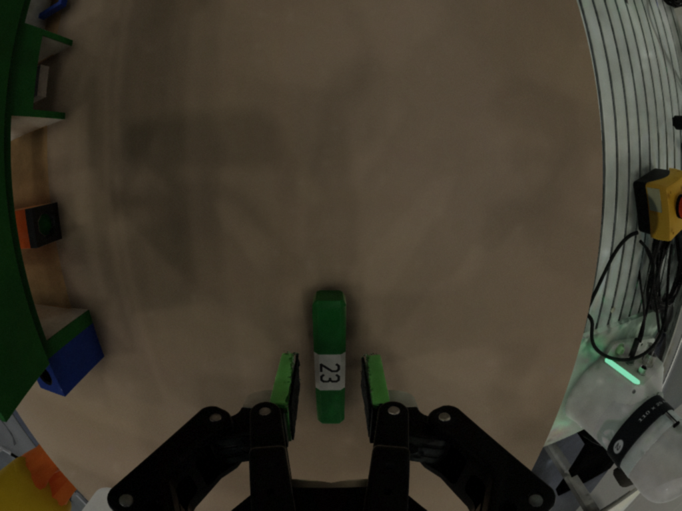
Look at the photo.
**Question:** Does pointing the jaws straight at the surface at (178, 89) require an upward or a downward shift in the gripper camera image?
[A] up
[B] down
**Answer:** A

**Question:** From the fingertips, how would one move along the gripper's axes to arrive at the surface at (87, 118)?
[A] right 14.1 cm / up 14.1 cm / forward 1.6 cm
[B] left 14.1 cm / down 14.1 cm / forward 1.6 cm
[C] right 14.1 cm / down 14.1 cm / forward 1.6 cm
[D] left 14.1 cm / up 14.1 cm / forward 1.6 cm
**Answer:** D

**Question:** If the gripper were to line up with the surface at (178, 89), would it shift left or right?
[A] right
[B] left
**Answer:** B

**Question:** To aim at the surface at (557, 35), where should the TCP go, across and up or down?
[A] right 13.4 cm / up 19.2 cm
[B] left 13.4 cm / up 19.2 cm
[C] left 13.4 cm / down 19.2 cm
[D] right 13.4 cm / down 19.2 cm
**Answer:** A

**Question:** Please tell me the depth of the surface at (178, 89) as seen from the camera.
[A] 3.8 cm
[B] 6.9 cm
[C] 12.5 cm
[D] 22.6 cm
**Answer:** C

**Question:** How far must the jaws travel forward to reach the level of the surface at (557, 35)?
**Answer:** 1.6 cm.

